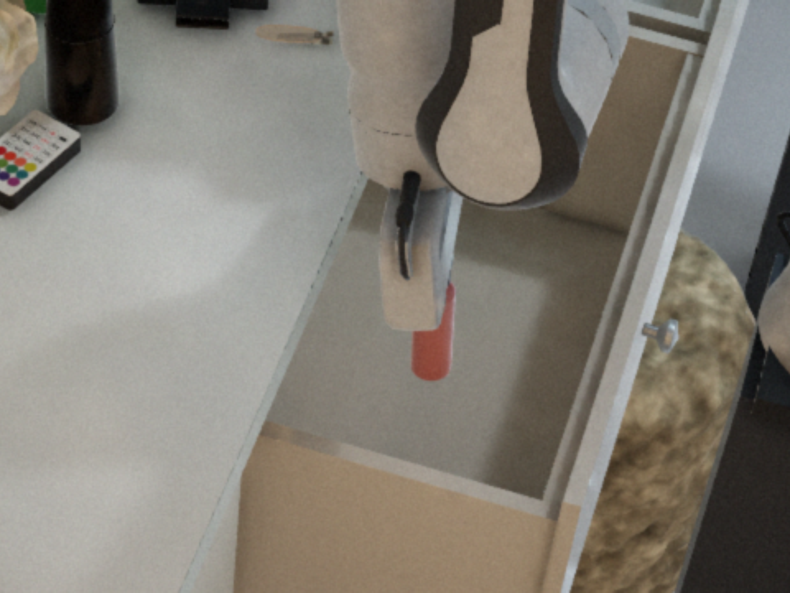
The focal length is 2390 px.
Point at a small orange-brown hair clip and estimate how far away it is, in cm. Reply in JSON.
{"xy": [269, 30], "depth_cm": 176.8}
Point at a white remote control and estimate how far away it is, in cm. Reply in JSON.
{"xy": [46, 152], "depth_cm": 164.5}
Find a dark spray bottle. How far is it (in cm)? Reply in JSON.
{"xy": [71, 74], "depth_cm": 165.0}
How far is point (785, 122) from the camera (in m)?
3.094
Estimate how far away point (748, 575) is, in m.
1.712
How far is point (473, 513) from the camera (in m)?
1.600
